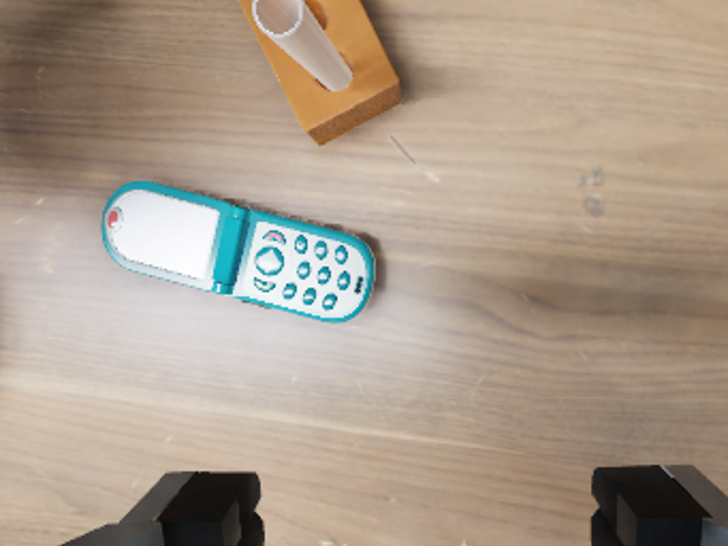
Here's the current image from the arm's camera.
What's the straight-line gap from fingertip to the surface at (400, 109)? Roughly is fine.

roughly 26 centimeters

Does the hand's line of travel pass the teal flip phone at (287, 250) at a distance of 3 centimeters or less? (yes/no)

no

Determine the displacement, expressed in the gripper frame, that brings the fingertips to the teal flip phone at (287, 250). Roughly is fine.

left by 7 centimeters, up by 3 centimeters, forward by 21 centimeters

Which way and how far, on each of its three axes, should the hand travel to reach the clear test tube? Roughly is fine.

left by 4 centimeters, up by 12 centimeters, forward by 10 centimeters

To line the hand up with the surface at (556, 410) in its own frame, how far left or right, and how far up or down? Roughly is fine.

right by 8 centimeters, down by 7 centimeters

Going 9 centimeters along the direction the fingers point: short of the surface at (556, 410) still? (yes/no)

yes

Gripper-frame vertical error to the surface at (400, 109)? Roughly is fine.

up by 11 centimeters

